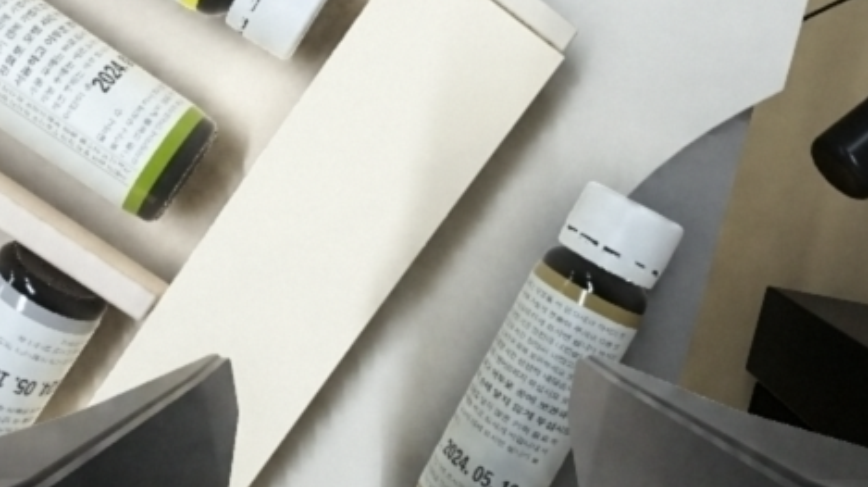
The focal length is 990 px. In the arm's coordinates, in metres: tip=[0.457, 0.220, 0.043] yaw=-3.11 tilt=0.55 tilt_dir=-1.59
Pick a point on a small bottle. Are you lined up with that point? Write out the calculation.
Small bottle: pixel (539, 352)
Going straight down, the gripper lands at: (388, 271)
Error right in the image ≈ 0.029 m
Error up in the image ≈ -0.018 m
Image right, in the arm's axes = (cos(yaw), sin(yaw)) = (cos(-3.11), sin(-3.11)) = (-1.000, -0.032)
Image up, in the arm's axes = (-sin(yaw), cos(yaw)) = (0.032, -1.000)
Move = error right × image right + error up × image up = 0.029 × (-1.000, -0.032) + (-0.018) × (0.032, -1.000) = (-0.030, 0.017) m
Target = tip + move = (0.457, 0.220) + (-0.030, 0.017) = (0.427, 0.237) m
Length of the move = √((-0.030)² + 0.017²) = 0.034 m
Lined up (within 0.02 m)? 0.034 ≥ 0.02, so no
